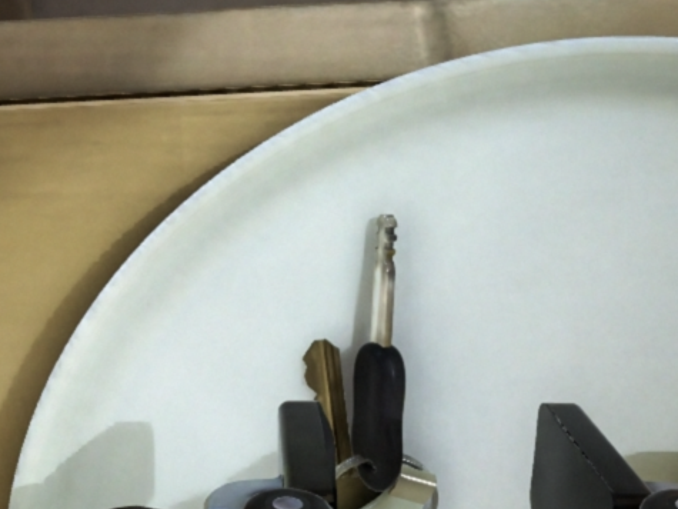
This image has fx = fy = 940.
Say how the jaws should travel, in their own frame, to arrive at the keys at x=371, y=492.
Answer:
left 0.4 cm, then down 3.1 cm, then forward 4.2 cm
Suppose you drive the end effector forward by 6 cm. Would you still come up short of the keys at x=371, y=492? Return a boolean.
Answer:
false
